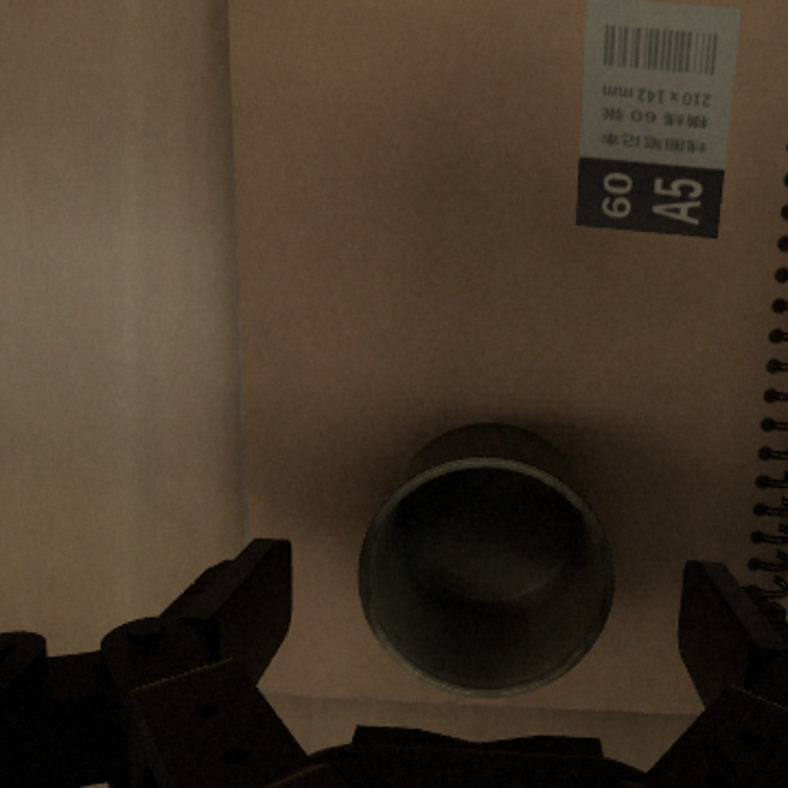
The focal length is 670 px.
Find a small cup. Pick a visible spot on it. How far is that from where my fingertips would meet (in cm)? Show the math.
Where the fingertips would meet: pixel (486, 579), depth ~ 15.1 cm
Small cup: pixel (491, 535), depth ~ 18.0 cm
Ahead = object depth - fingertip depth = 18.0 - 15.1 = 2.9 cm
Right of the fingertips ~ 0.1 cm
Down from the fingertips ~ -0.4 cm
Total distance = sqrt(ahead**2 + right**2 + down**2) = sqrt(2.9**2 + 0.1**2 + (-0.4)**2) = 2.9 cm
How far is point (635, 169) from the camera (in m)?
0.170
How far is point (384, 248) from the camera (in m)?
0.175
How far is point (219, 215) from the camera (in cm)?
18.6
